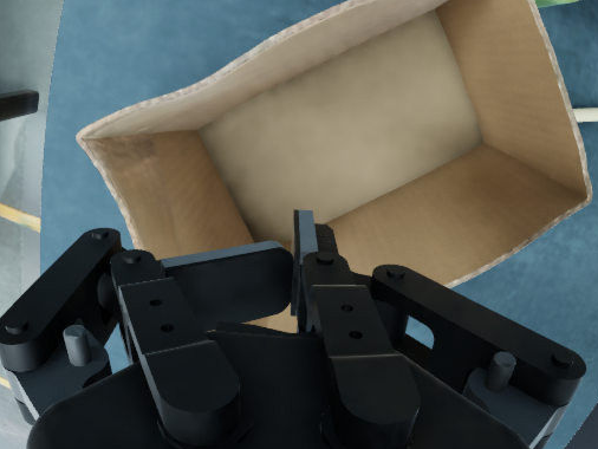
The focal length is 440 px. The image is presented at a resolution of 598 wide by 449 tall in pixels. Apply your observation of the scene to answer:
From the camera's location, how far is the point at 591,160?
1.157ft

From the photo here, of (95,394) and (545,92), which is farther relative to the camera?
(545,92)

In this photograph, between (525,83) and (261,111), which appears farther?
(261,111)

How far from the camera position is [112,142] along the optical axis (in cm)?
22.4

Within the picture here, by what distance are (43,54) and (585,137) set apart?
4.120 ft

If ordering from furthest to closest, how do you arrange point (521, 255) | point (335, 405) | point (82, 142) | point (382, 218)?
point (521, 255) > point (382, 218) > point (82, 142) > point (335, 405)

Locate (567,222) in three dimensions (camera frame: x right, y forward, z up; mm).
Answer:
(266, 375, -3)

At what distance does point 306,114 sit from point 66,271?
0.268m

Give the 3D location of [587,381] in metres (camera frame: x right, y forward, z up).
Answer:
(0.369, 0.451, -0.208)

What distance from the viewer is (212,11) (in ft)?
1.027

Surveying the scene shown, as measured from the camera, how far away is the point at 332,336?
7.7cm

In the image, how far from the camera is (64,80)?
0.331 meters

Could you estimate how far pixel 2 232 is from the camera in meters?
1.203

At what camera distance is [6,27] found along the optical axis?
97.5 centimetres

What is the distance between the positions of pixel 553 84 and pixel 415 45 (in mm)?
150

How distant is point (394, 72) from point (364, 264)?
157 millimetres

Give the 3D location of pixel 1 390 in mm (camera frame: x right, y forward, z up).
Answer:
(-1251, 1468, -741)

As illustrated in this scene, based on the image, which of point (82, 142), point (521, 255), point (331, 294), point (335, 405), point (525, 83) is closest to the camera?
point (335, 405)

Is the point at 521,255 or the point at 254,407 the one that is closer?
the point at 254,407

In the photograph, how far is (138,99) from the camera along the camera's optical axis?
33.8 cm

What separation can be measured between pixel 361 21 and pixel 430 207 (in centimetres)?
14.1

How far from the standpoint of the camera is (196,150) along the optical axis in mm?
327

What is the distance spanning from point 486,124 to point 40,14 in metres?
1.197
